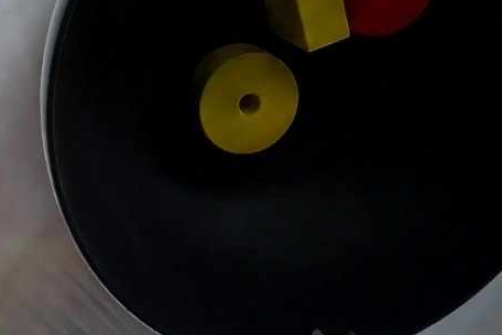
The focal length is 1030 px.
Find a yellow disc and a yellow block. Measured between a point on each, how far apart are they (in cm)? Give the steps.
Yellow disc: pixel (268, 119), depth ≈ 34.2 cm
Yellow block: pixel (304, 12), depth ≈ 31.6 cm
Offset in the image plane ≈ 3.2 cm
Depth offset = 34.2 - 31.6 = 2.6 cm
Straight-line distance = sqrt(offset in the image plane^2 + depth offset^2) = sqrt(3.2^2 + 2.6^2) = 4.1 cm
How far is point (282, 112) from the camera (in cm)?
34.2
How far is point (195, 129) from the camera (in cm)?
35.2
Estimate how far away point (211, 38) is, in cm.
34.2
